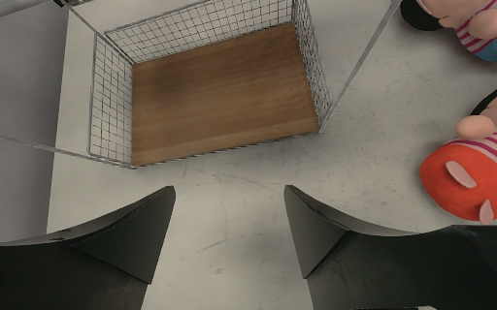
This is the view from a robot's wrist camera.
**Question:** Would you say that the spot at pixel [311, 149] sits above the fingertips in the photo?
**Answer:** Yes.

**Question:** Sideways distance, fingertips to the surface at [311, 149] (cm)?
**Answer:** Right 10.8 cm.

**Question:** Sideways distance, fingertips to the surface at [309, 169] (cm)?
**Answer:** Right 10.3 cm.

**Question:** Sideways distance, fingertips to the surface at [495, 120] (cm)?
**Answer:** Right 27.0 cm.

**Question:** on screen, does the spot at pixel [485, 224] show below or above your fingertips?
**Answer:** Below.

